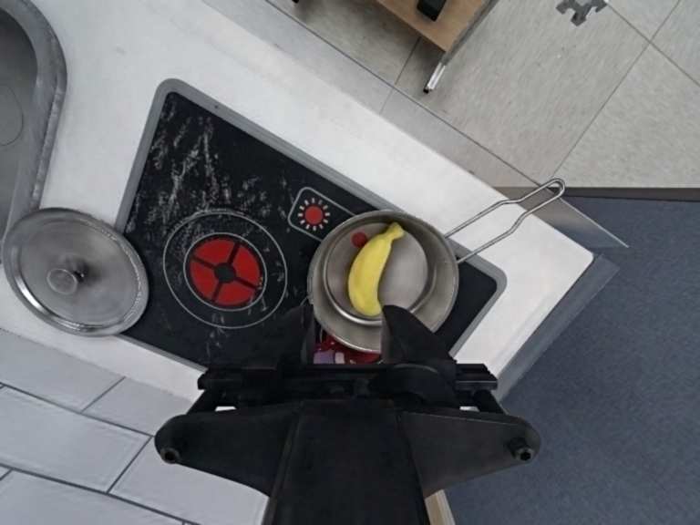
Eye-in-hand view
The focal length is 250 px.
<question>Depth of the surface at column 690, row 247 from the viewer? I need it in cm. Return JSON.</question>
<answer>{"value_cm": 26.0}</answer>
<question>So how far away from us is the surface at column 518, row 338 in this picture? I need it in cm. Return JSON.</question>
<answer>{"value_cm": 21.1}</answer>
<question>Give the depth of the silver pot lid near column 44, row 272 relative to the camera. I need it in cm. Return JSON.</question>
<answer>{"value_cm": 17.8}</answer>
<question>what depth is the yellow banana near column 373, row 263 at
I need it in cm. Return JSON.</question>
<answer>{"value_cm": 16.4}</answer>
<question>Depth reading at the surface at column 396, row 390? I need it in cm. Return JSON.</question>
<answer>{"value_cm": 7.2}</answer>
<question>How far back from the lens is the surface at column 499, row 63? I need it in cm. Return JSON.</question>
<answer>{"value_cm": 74.3}</answer>
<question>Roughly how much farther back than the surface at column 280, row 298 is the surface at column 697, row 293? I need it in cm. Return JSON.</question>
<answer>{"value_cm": 5.1}</answer>
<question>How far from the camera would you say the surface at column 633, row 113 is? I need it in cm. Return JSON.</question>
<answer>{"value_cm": 79.2}</answer>
